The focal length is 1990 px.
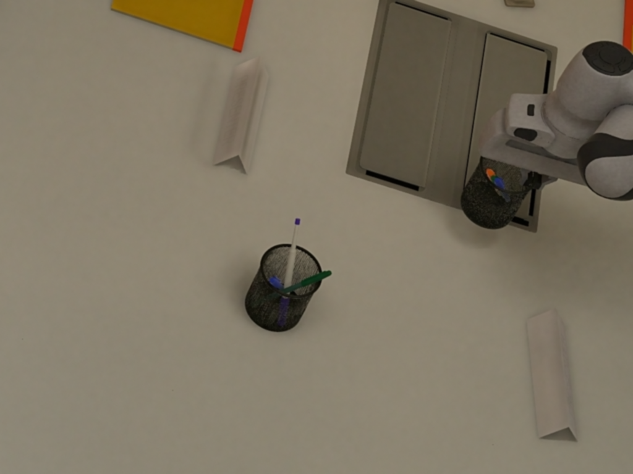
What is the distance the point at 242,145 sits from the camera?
2.937 meters

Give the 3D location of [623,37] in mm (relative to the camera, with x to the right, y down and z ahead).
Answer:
(518, -337, 3356)

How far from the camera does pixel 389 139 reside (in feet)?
10.093

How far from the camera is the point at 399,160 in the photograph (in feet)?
10.030

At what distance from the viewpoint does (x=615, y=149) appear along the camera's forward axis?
8.614ft

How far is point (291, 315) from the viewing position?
109.40 inches

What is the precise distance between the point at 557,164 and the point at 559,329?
25.1 cm

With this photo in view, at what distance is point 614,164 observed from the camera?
2.629 meters

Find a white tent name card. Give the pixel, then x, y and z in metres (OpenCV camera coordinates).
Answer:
[549, 381], at (0.336, 0.209, 2.871)

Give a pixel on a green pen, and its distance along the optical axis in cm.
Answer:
[317, 278], 275.7 cm

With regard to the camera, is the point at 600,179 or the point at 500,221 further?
the point at 500,221

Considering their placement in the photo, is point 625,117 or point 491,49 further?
point 491,49

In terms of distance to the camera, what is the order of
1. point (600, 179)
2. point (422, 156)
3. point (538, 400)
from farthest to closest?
1. point (422, 156)
2. point (538, 400)
3. point (600, 179)

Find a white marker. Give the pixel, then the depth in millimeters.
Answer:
(288, 266), 2782 millimeters

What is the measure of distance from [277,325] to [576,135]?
19.47 inches

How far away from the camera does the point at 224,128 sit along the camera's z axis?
298.7 cm

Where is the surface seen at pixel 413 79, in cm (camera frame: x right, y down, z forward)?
(15.4, -25.1, 316.3)

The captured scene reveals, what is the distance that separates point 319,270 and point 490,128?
1.045 ft

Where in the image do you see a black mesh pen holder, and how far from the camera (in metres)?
[479, 202], 2.906 metres

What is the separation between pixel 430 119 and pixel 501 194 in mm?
294

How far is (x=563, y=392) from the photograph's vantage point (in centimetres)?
284.5
